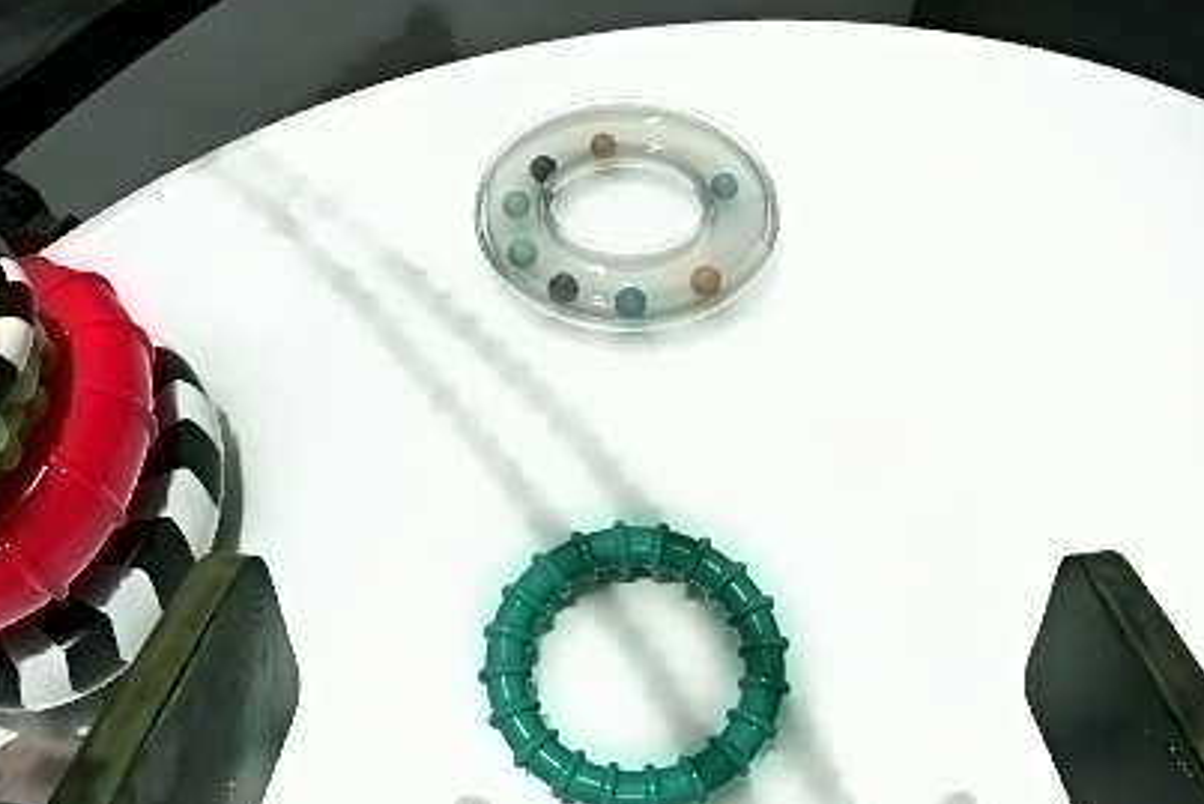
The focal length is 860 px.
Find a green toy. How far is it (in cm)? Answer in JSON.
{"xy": [763, 647], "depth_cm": 16.6}
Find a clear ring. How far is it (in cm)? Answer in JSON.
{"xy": [512, 222], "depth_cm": 21.4}
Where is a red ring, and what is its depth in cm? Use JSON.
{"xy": [37, 512], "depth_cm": 13.3}
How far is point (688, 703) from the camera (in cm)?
17.1
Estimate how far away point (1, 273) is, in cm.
13.5
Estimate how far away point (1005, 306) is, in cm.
23.4
